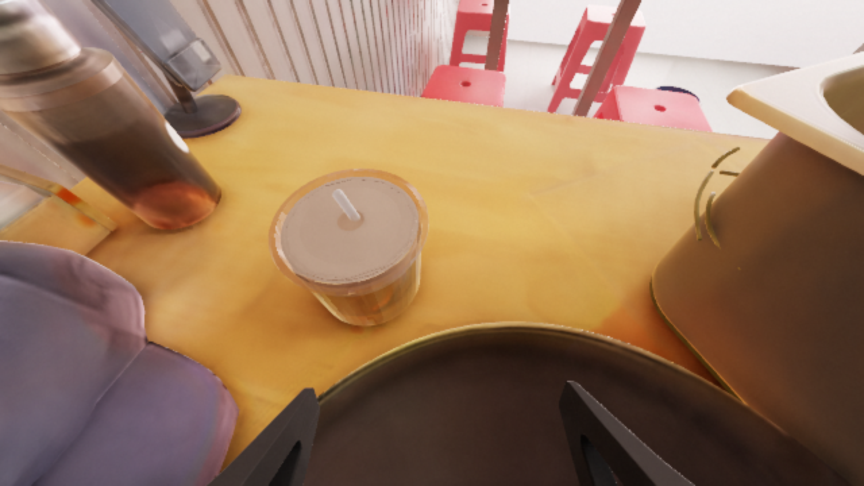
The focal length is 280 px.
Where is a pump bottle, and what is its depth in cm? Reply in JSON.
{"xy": [130, 154], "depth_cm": 20.2}
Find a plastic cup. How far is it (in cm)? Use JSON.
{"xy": [347, 309], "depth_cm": 17.8}
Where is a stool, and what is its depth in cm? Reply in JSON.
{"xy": [602, 19], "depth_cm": 141.4}
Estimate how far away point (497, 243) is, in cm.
25.4
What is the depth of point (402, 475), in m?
0.158
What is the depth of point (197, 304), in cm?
21.9
